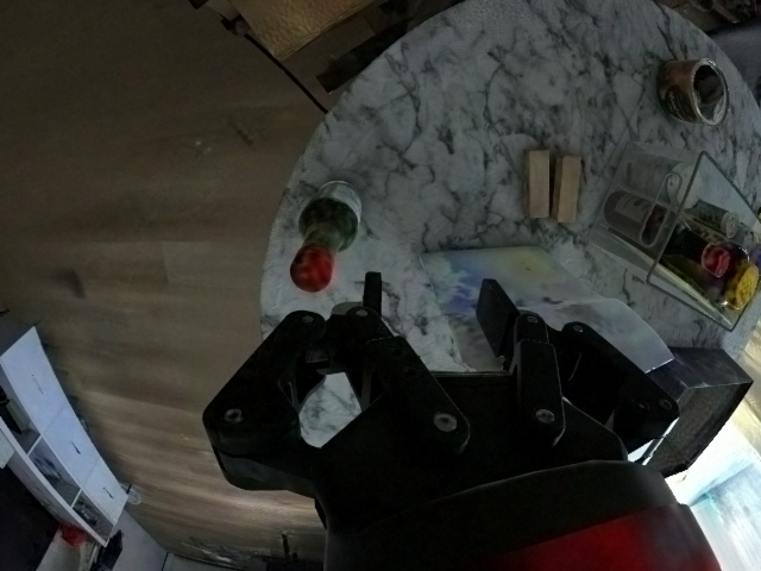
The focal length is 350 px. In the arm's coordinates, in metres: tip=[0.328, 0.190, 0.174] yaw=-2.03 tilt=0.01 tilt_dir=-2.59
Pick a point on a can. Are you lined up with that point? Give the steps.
Can: at (687, 92)
Spot straight below the gripper: (398, 199)
Gap right in the picture ≈ 0.314 m
Gap up in the picture ≈ 0.188 m
Picture right, in the arm's axes = (cos(yaw), sin(yaw)) = (cos(-2.03), sin(-2.03)) = (-0.443, -0.896)
Picture up, in the arm's axes = (-sin(yaw), cos(yaw)) = (0.896, -0.443)
Move = gap right × picture right + gap up × picture up = 0.314 × (-0.443, -0.896) + 0.188 × (0.896, -0.443) = (0.029, -0.365) m
Goal = tip + move = (0.328, 0.190) + (0.029, -0.365) = (0.357, -0.175) m
Distance to move = √(0.029² + (-0.365)²) = 0.366 m
Lined up (within 0.02 m)? 0.366 ≥ 0.02, so no
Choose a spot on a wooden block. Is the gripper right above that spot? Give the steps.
Wooden block: at (570, 182)
Spot straight below the gripper: (398, 199)
Gap right in the picture ≈ 0.188 m
Gap up in the picture ≈ 0.044 m
Picture right, in the arm's axes = (cos(yaw), sin(yaw)) = (cos(-2.03), sin(-2.03)) = (-0.443, -0.896)
Picture up, in the arm's axes = (-sin(yaw), cos(yaw)) = (0.896, -0.443)
Move = gap right × picture right + gap up × picture up = 0.188 × (-0.443, -0.896) + 0.044 × (0.896, -0.443) = (-0.044, -0.188) m
Goal = tip + move = (0.328, 0.190) + (-0.044, -0.188) = (0.284, 0.002) m
Distance to move = √((-0.044)² + (-0.188)²) = 0.193 m
Lined up (within 0.02 m)? 0.193 ≥ 0.02, so no
